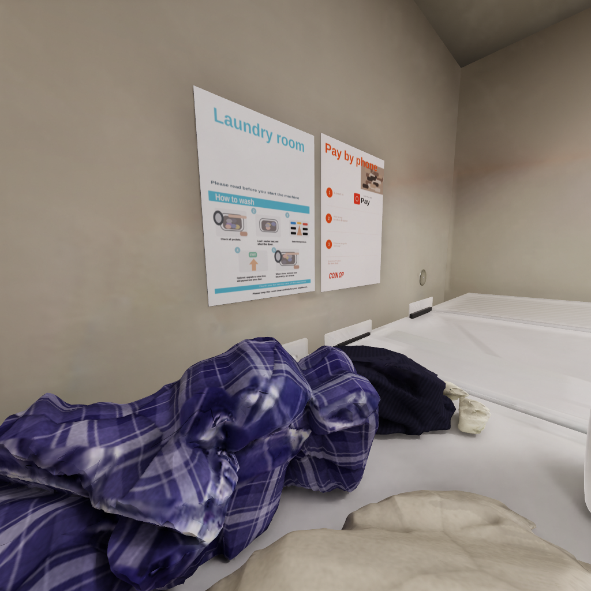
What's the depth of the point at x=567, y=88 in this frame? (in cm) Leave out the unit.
135.2
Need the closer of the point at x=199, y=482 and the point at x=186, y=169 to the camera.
point at x=199, y=482
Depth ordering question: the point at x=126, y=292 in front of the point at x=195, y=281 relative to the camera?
Yes.
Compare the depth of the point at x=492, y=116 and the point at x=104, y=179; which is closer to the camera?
point at x=104, y=179
